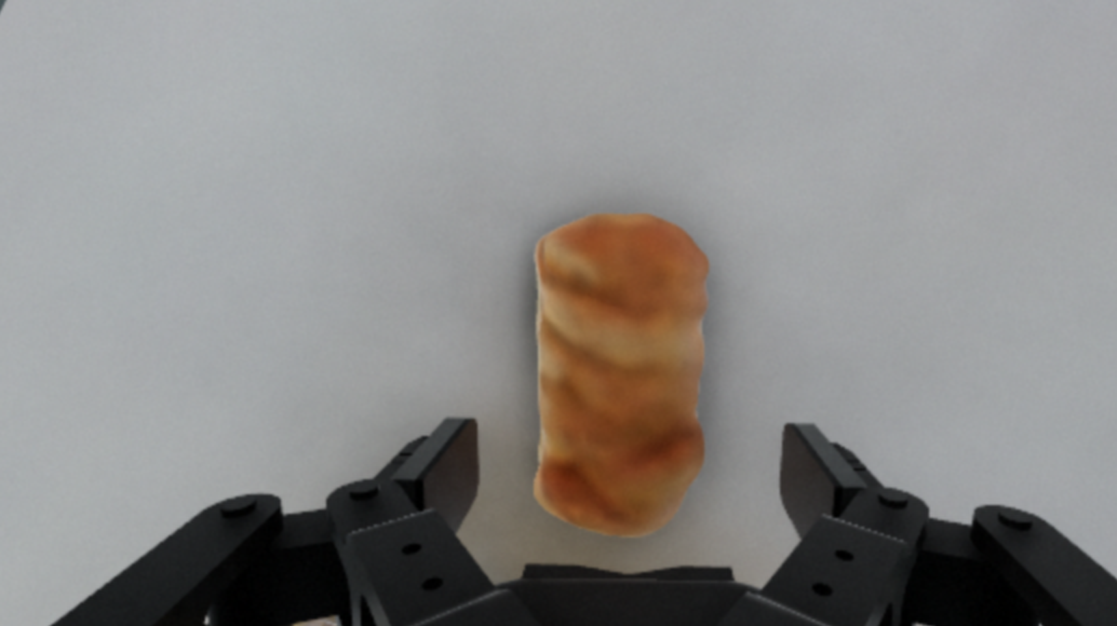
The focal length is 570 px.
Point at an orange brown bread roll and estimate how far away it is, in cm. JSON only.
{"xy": [644, 268], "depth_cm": 17.3}
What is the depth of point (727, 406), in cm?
21.8
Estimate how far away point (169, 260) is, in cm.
20.6
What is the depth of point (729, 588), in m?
0.08
